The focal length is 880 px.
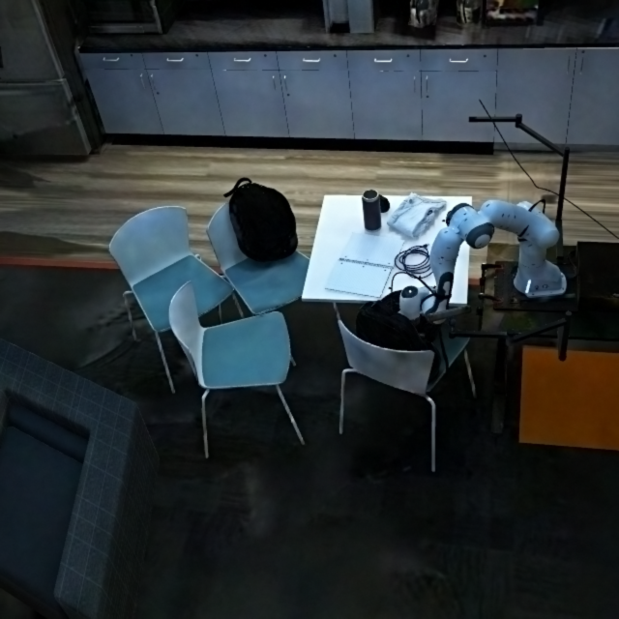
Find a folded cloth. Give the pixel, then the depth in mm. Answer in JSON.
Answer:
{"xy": [409, 220], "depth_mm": 4286}

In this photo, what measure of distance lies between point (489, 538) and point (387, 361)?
0.931 meters

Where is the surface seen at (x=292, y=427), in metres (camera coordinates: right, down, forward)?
(-0.086, 0.603, 4.461)

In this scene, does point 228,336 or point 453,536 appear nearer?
point 453,536

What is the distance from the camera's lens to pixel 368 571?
3869 mm

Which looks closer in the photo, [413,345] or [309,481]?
[413,345]

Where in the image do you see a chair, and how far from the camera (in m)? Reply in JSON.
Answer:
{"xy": [162, 250], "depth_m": 4.722}

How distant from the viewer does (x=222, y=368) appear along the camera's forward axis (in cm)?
421.9

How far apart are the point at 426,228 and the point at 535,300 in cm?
74.2

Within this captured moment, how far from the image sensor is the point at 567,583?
372.6 cm

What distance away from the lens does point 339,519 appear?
13.331 feet

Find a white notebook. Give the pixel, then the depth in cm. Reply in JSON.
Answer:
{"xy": [366, 267], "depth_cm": 416.7}

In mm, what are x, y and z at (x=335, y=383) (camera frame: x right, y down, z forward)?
(135, 391, 4631)

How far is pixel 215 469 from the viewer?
170.78 inches

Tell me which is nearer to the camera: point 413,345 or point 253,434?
point 413,345

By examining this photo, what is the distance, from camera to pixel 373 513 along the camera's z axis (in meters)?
4.068

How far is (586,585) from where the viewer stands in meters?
3.711

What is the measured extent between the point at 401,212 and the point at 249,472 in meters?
1.485

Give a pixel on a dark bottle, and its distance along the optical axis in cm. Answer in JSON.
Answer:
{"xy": [371, 208], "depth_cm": 422.9}

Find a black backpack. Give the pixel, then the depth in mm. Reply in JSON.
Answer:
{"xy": [259, 212], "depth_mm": 4493}

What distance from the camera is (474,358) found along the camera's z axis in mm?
4641

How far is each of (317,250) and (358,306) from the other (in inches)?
31.13
